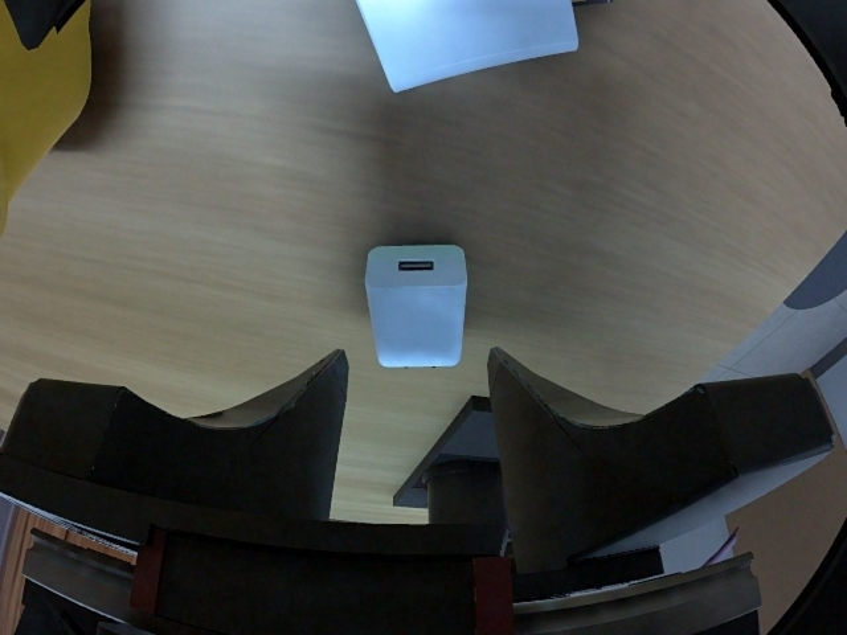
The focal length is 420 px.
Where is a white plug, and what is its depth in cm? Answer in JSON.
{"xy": [426, 282], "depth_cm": 14.4}
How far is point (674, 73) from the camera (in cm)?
10.3
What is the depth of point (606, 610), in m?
0.03
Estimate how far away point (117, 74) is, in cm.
9.7
